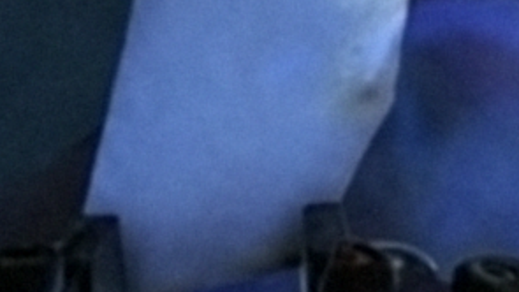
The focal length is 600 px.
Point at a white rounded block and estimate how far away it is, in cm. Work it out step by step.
Location: (229, 120)
Edges: (121, 54), (386, 112)
Size in the image = √((386 − 121)² + (112 − 54)²) = 271 px
Real size ≈ 5.2 cm
Distance = focal length × real size / size in the image = 600 × 5.2 / 271 = 11.5 cm
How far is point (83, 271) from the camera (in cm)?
9.6
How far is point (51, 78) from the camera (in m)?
0.222
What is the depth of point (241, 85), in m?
0.109
